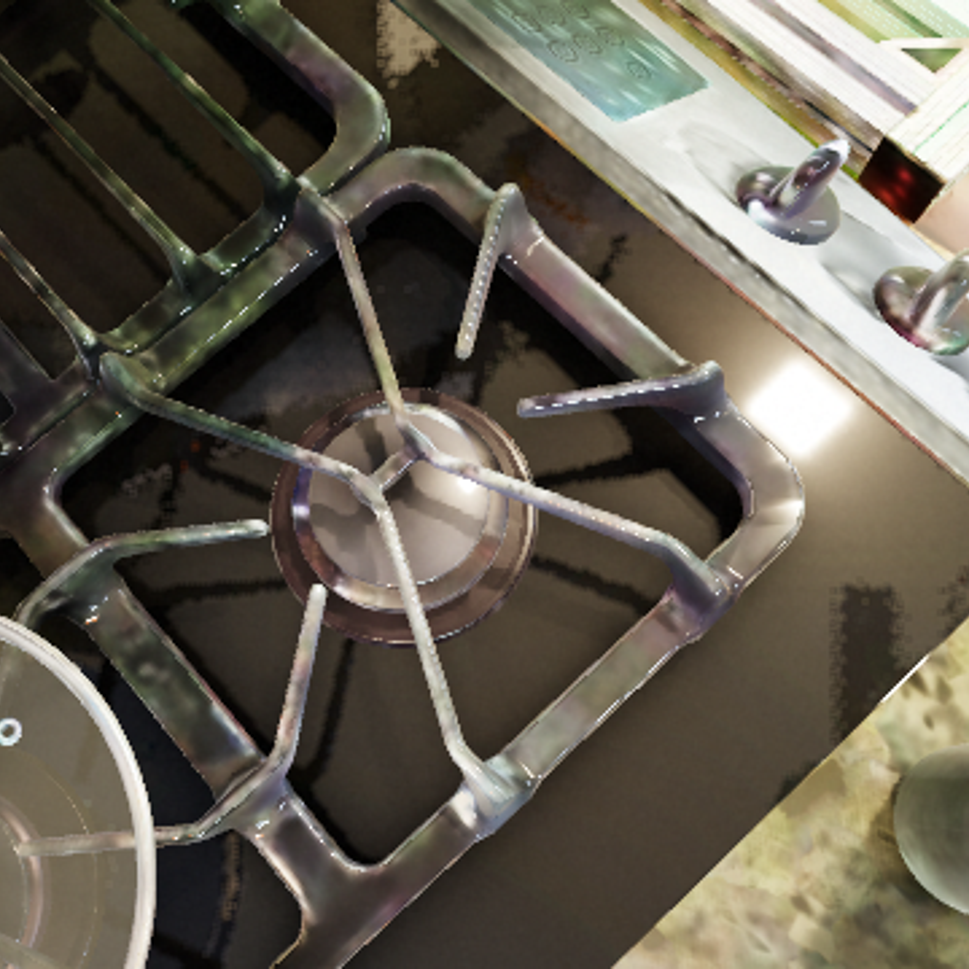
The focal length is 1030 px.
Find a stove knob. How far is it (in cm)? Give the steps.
Pixel: (773, 195)
Opposite edges: (790, 167), (818, 244)
Size in the image = √((818 − 790)² + (244 − 167)²) = 82 px
Physical size ≈ 3.6 cm
Distance from the camera = focal length × physical size / size in the image = 1030 × 3.6 / 82 = 45.2 cm
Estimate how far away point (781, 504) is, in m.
0.373
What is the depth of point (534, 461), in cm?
41.8
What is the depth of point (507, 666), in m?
0.396
